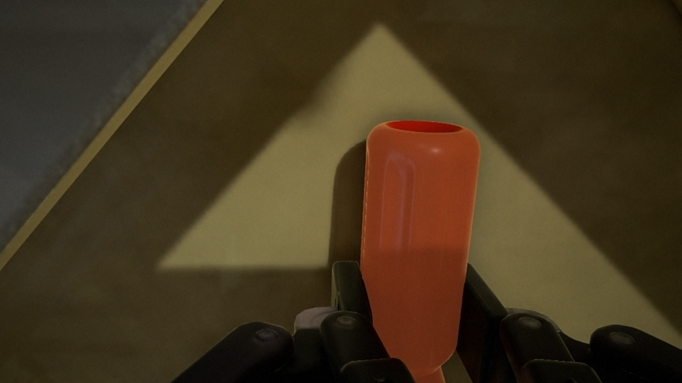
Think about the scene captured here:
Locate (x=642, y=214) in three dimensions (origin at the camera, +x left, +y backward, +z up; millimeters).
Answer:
(-105, -196, -8)

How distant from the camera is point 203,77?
0.155 metres

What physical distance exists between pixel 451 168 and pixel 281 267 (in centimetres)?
7.2

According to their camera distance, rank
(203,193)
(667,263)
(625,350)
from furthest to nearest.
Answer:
(667,263), (203,193), (625,350)

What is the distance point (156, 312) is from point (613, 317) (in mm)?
168

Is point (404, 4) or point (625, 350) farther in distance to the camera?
point (404, 4)

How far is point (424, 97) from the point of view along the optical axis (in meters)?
0.168

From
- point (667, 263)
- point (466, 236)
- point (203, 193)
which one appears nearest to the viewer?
point (466, 236)

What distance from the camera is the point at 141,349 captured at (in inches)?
7.28

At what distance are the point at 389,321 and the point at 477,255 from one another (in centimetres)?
5.5

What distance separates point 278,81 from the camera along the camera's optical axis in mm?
159

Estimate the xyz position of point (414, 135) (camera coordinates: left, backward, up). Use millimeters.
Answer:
(-18, -136, 14)

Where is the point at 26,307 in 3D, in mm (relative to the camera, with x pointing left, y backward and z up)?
(102, -173, -37)

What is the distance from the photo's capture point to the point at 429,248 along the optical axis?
14.1 cm

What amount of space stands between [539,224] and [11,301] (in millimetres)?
177

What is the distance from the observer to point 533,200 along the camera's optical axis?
0.187m

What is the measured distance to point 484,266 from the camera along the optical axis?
0.635ft

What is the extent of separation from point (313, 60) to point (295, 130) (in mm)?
22

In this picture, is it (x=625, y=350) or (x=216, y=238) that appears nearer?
(x=625, y=350)

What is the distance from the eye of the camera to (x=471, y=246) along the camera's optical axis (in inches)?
7.48

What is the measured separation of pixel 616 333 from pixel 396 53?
0.093m

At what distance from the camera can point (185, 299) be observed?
0.180m

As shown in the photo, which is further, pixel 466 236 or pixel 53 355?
pixel 53 355
